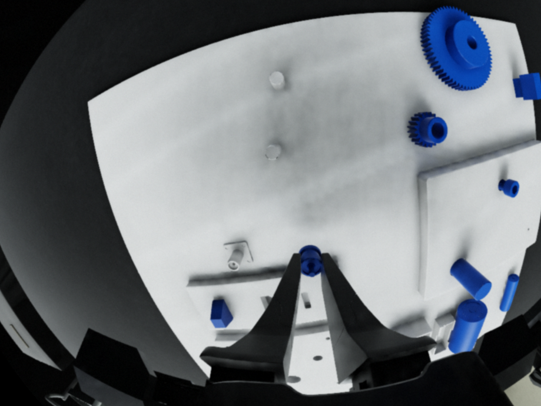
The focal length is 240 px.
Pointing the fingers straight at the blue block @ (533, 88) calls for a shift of one hundred seventy-nine millimetres to the right and one hundred thirteen millimetres up.
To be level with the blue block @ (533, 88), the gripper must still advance thirty-seven millimetres.
